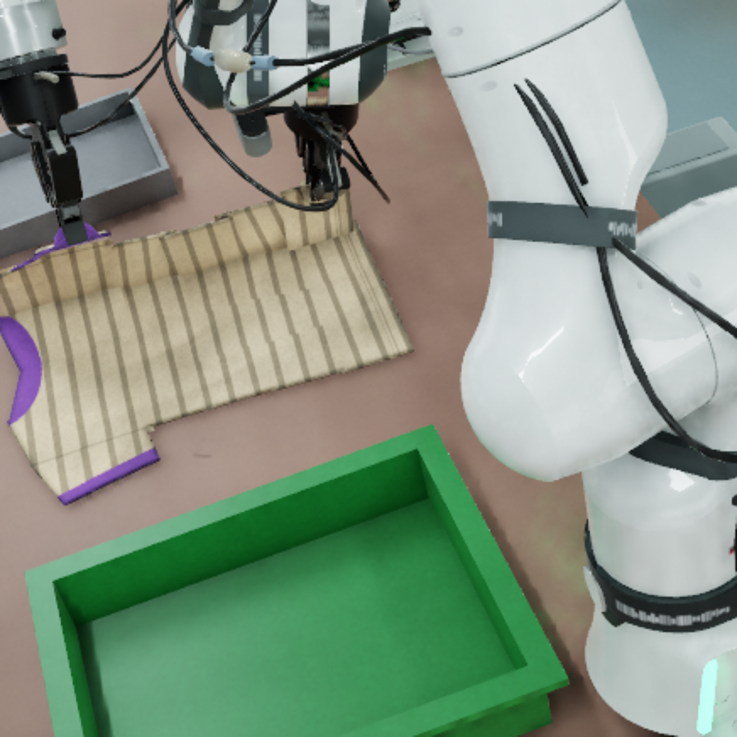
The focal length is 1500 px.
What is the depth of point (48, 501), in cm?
143.4
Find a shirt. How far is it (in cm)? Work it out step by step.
Location: (159, 313)
Edge pixels: (17, 387), (362, 233)
Size in the image = √((362 − 17)² + (387 − 233)²) = 378 px
Actual size ≈ 40.3 cm
Distance from the camera = focal length × actual size ÷ size in the image = 1500 × 40.3 ÷ 378 = 159.9 cm
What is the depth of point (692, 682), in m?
1.031
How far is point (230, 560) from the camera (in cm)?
130.1
